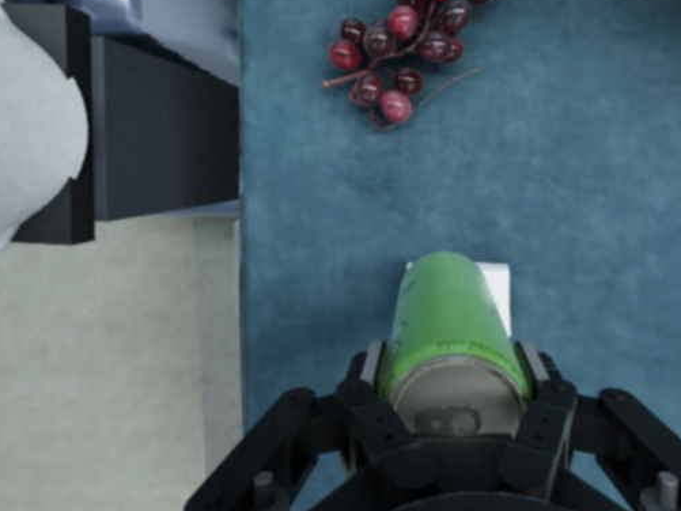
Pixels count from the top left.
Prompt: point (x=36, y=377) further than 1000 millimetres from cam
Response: yes

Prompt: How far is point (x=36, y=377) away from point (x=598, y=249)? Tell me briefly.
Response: roughly 1456 millimetres

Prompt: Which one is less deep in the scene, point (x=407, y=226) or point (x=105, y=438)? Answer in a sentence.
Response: It's point (x=407, y=226).

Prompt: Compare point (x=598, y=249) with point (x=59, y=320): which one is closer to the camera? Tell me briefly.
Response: Point (x=598, y=249), it seems.

